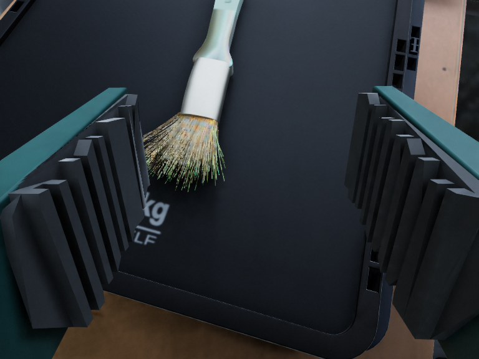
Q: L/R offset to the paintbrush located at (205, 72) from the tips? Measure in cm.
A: Left 2.3 cm
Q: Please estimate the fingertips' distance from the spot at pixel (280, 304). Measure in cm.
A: Roughly 9.3 cm
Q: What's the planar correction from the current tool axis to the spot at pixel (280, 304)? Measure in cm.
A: Right 1.5 cm, down 8.8 cm
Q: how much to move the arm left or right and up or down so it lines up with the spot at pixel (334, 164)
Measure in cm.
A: Right 4.4 cm, down 4.9 cm
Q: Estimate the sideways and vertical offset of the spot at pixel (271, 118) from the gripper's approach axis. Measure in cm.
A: Right 1.3 cm, down 3.4 cm
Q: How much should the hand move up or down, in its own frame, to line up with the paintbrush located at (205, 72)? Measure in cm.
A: Down 1.1 cm
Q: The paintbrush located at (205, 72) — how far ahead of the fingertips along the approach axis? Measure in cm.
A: Roughly 11.5 cm
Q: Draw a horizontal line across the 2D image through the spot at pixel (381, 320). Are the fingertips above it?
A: Yes
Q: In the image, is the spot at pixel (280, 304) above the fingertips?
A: No
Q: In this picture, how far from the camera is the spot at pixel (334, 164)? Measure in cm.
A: Roughly 17.6 cm
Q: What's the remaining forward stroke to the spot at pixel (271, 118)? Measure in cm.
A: Roughly 10.7 cm
